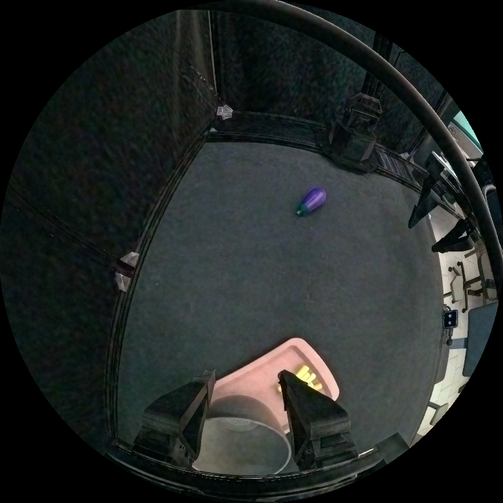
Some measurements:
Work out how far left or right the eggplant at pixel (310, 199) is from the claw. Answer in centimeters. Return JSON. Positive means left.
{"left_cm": -11.6}
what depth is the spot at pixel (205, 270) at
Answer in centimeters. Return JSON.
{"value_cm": 28.6}
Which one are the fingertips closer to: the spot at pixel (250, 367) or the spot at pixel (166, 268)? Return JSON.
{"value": "spot at pixel (250, 367)"}
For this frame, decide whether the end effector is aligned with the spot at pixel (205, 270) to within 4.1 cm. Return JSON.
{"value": false}
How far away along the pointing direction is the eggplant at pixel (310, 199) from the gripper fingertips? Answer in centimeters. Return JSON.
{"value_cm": 20.2}
